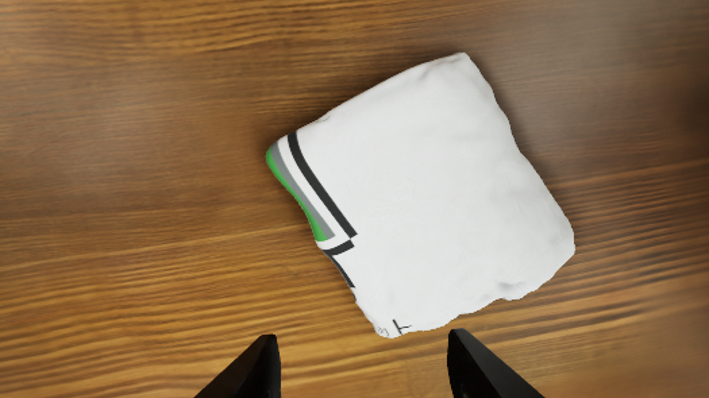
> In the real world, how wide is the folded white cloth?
Roughly 14.2 centimeters.
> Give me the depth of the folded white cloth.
About 24.4 centimeters from the camera.
